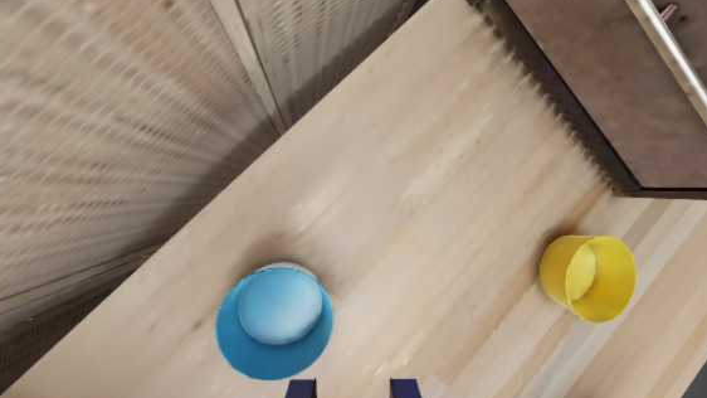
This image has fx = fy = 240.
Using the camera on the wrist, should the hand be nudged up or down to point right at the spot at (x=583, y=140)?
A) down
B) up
B) up
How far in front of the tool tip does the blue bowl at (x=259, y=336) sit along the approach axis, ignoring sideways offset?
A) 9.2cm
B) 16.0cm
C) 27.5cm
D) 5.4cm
B) 16.0cm
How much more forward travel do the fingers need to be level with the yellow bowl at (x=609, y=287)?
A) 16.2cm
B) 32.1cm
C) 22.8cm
C) 22.8cm
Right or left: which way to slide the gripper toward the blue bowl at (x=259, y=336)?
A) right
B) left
B) left
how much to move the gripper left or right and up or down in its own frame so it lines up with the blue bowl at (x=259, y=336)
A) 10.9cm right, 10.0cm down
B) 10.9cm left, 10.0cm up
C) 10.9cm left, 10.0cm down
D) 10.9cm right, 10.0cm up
C) 10.9cm left, 10.0cm down
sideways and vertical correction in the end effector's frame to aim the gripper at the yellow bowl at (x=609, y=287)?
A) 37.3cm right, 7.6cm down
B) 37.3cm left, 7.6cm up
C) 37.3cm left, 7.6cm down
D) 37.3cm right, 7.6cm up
A) 37.3cm right, 7.6cm down
